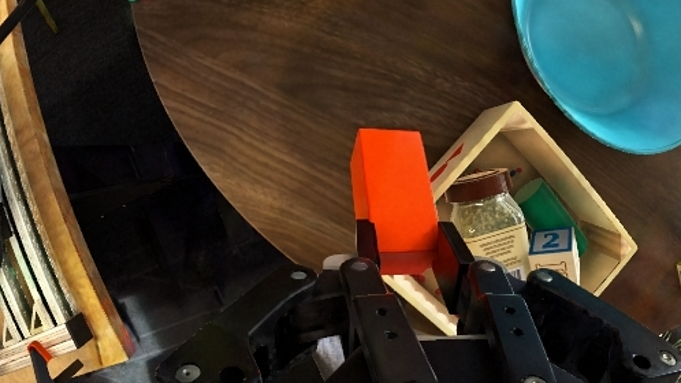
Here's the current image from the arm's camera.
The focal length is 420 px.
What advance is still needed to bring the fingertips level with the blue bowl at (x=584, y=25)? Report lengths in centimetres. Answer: 15.0
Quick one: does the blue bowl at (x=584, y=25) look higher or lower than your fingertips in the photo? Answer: higher
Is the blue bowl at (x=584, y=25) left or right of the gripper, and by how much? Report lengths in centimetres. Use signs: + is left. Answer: -16.4
